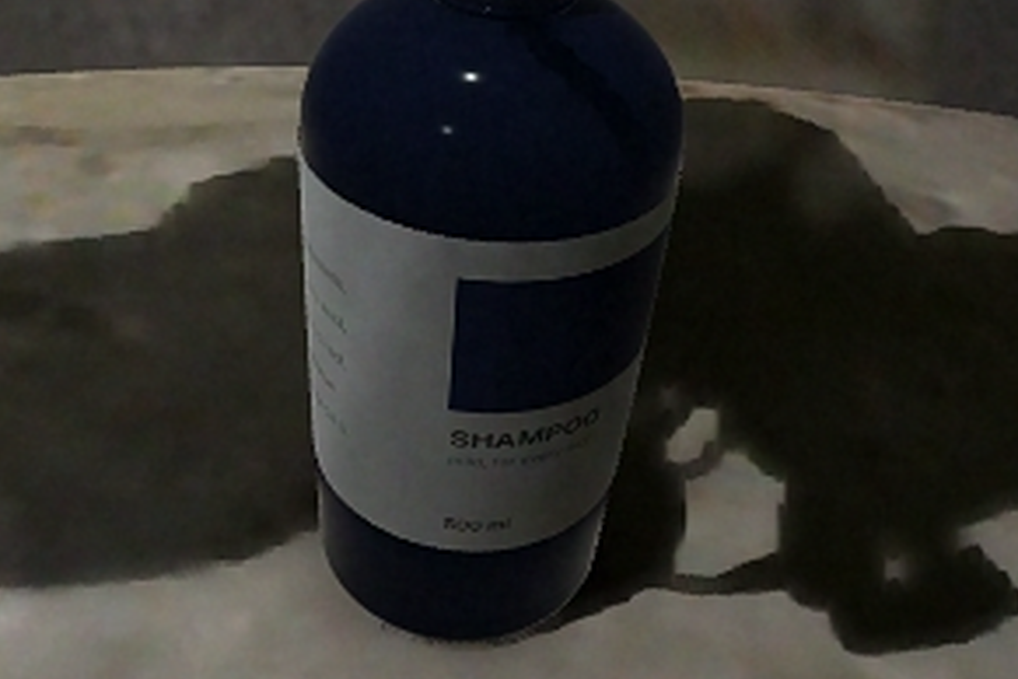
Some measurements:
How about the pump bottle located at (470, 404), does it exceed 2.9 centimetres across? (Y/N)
Y
